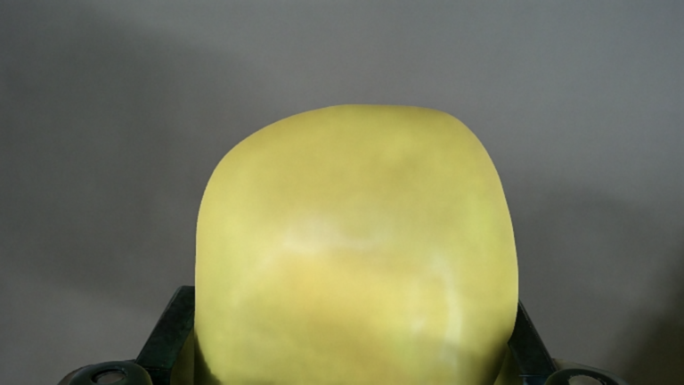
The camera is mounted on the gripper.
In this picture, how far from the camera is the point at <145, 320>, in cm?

26 cm.

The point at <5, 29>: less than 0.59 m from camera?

Yep.

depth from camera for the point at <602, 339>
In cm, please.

27 cm.

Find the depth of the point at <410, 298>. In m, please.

0.11 m.

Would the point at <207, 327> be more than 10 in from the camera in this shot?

Nope.

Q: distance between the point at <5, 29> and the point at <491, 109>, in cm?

16 cm.

